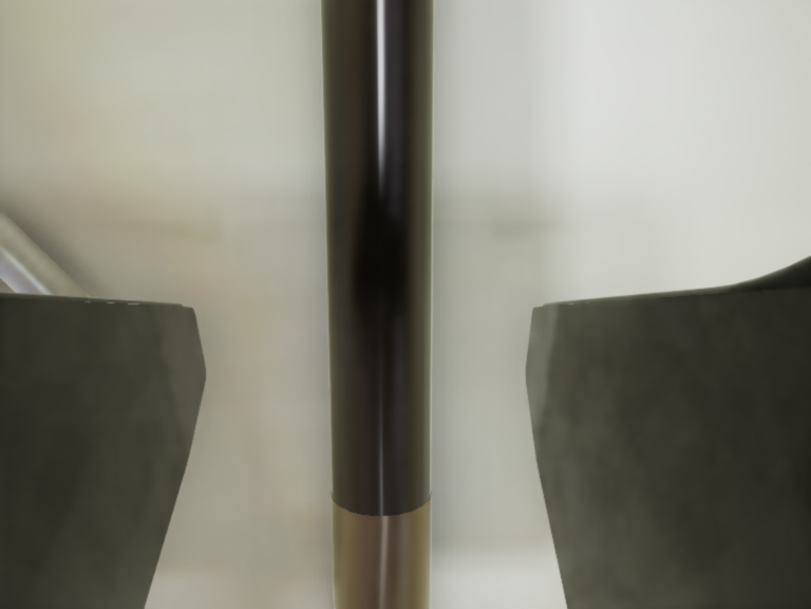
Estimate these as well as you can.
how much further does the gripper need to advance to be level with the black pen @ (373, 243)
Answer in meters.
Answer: 0.014 meters
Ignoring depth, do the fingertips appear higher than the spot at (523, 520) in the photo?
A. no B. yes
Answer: B
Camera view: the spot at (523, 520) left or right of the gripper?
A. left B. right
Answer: B
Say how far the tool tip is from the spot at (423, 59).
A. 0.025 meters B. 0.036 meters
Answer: B
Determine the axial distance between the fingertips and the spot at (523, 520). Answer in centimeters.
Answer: 0.7 centimeters
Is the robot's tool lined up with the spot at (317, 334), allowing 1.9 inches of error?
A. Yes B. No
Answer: A
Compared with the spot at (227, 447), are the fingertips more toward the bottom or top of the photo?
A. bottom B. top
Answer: B
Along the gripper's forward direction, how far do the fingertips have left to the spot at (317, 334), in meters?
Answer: 0.020 meters
